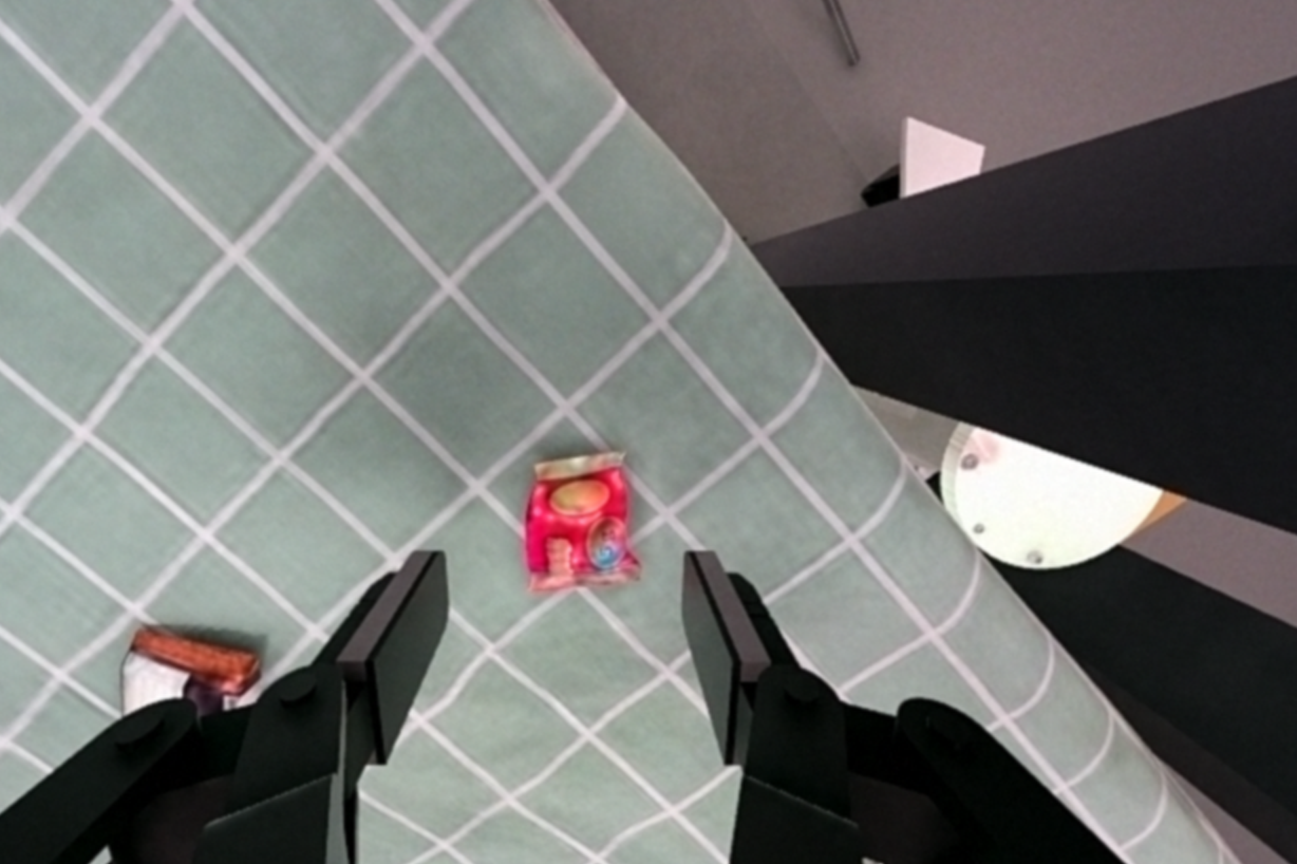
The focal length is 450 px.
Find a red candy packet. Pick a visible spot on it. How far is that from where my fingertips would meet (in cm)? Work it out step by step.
Where the fingertips would meet: pixel (564, 589), depth ≈ 11.3 cm
Red candy packet: pixel (595, 504), depth ≈ 13.4 cm
Ahead = object depth − fingertip depth = 13.4 − 11.3 = 2.1 cm
Right of the fingertips ≈ 0.8 cm
Down from the fingertips ≈ -1.6 cm
Straight-line distance = √(ahead² + right² + down²) = √(2.1² + 0.8² + (-1.6)²) = 2.8 cm
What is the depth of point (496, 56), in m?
0.118
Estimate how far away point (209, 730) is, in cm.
6.9
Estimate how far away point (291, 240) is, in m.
0.127
